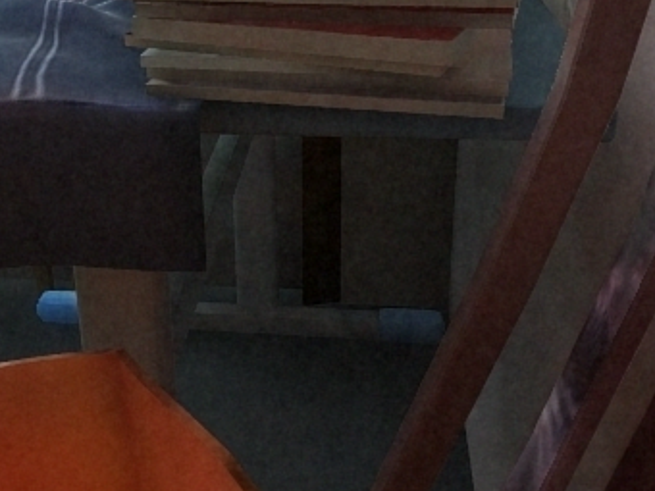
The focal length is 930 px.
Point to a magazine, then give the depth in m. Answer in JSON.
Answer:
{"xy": [276, 79], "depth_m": 0.500}

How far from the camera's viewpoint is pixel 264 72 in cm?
49.9

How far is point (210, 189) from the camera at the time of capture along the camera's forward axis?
1041mm

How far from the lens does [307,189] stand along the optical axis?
1.579m

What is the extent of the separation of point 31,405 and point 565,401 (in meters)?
0.208

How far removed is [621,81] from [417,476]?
9.81 inches

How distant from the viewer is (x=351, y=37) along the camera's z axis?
46.6 centimetres

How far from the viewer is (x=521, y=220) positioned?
477 mm

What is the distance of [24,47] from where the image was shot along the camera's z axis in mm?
578

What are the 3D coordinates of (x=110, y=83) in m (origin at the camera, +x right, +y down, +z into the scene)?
(-0.124, -0.093, 0.522)

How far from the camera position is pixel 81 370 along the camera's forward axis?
22.4cm

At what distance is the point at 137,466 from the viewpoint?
0.236 metres

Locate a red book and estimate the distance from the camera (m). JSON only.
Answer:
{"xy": [293, 14], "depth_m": 0.486}

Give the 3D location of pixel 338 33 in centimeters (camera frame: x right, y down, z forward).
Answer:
(0.6, -10.7, 46.8)
